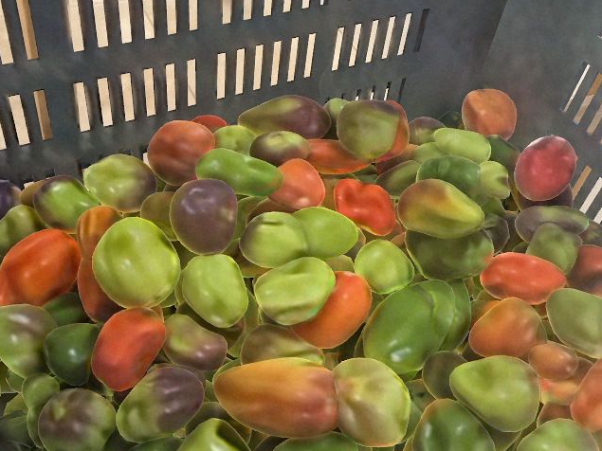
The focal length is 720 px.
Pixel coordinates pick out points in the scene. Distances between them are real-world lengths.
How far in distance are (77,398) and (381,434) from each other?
154mm

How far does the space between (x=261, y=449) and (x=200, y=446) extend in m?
0.040

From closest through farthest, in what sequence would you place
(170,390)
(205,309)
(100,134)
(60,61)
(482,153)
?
(170,390)
(205,309)
(60,61)
(100,134)
(482,153)

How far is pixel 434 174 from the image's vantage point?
48.0cm

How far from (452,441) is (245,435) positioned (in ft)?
0.352

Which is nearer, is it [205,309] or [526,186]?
[205,309]

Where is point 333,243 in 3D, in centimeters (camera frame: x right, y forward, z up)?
(1.9, 41.5, -1.0)

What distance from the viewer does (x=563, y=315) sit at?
0.433 meters

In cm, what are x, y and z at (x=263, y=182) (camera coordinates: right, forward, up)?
(-2.3, 43.2, 2.6)

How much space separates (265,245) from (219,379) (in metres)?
0.084

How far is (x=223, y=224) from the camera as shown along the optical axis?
1.350ft

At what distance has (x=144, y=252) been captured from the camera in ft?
1.275

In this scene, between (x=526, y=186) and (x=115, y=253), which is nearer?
(x=115, y=253)

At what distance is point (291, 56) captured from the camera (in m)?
1.706

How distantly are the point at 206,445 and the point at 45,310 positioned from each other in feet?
0.421

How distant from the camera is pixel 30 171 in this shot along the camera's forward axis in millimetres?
474

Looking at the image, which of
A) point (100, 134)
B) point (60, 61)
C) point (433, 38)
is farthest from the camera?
point (433, 38)

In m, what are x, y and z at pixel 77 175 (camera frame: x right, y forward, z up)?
(-0.154, 0.496, 0.034)

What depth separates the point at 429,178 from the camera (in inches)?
18.87

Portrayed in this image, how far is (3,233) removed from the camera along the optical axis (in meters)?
0.436

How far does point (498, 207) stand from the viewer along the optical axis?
0.549 meters

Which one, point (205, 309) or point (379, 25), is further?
point (379, 25)

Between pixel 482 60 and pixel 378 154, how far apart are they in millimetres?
183
